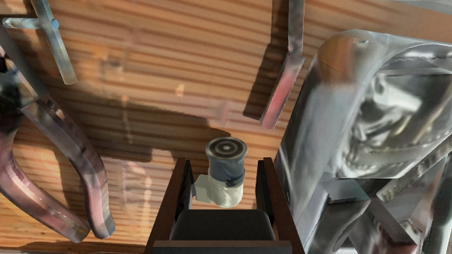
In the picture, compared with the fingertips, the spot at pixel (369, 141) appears higher.
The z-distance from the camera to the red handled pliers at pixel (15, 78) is 4.5 in.
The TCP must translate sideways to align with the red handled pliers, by 3.8 in to the left.
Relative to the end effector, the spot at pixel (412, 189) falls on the right.
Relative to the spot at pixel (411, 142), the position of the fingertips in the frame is lower.
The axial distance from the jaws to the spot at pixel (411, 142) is 0.4 in.
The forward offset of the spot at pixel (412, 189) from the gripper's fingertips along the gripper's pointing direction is 1.1 in.
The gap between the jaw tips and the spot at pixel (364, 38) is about 3.8 in.
